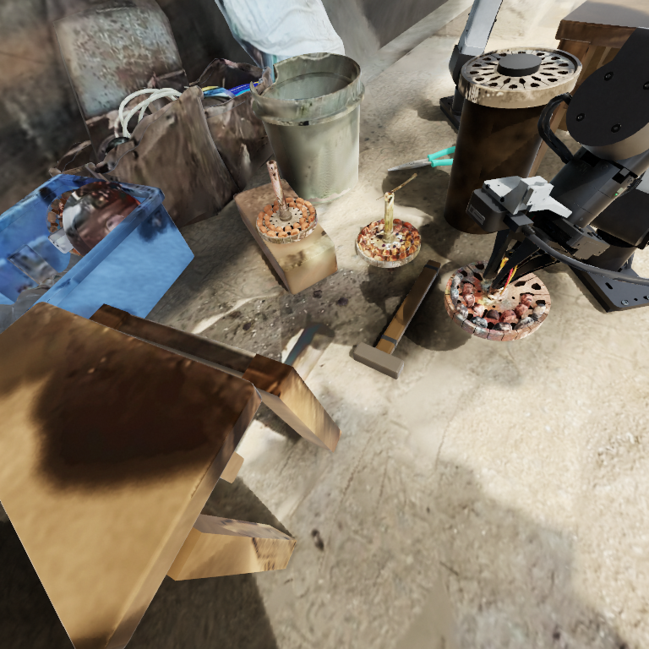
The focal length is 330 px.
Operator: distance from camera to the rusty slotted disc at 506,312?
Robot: 0.415 metres
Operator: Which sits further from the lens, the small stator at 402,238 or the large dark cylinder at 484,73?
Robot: the small stator
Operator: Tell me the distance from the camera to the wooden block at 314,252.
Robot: 0.618 metres
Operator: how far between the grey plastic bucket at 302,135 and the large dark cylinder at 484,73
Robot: 0.334 metres
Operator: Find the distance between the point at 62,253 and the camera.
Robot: 0.771 metres
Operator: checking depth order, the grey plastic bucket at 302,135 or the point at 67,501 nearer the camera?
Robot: the point at 67,501
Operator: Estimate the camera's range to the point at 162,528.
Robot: 0.227 metres
